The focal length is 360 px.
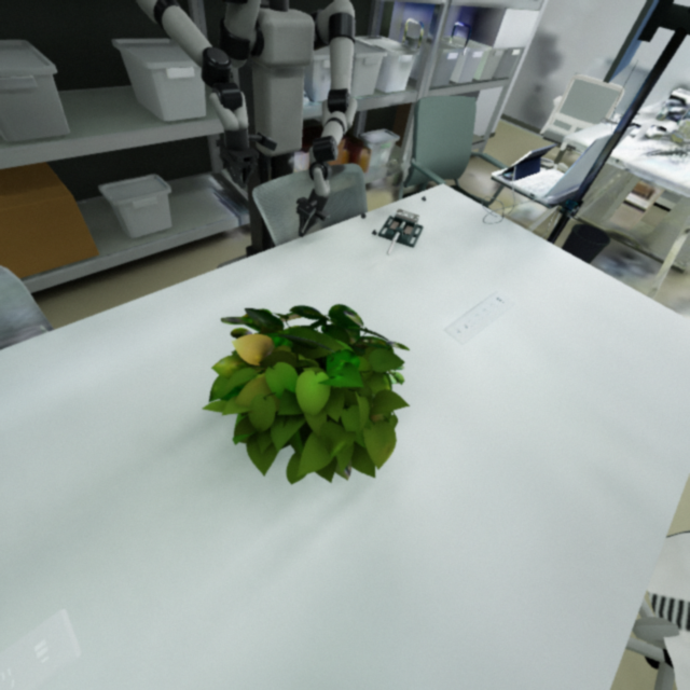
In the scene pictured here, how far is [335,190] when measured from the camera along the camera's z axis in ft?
4.157

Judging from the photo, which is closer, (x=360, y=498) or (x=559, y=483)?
(x=360, y=498)

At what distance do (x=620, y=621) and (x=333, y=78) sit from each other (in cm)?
153.6

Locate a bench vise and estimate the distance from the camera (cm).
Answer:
[397,233], 121.6 cm

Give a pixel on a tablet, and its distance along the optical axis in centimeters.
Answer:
(532, 157), 145.0 centimeters

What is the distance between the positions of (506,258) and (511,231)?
0.209 meters

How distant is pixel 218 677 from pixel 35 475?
1.476 feet

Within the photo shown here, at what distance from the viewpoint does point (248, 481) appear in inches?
26.11

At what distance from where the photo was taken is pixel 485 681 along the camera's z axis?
1.722 ft

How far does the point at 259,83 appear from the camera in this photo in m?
1.197

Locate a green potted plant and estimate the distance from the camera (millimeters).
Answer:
[295, 376], 533 millimeters

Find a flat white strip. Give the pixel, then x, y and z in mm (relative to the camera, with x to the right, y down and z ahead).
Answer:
(492, 312), at (440, -98, 1070)

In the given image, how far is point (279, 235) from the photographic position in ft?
3.786

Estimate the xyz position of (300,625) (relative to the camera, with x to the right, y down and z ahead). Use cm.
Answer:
(-6.7, 42.2, 53.8)

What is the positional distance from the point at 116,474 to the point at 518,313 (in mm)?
1086

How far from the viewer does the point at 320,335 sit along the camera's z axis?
59.7 centimetres

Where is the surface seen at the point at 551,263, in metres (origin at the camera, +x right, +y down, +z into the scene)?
(0.748, -0.295, 1.296)

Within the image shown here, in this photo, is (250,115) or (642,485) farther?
(250,115)

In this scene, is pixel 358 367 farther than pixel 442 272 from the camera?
No

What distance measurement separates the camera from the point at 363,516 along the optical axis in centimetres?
65.0

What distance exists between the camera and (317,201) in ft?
3.553
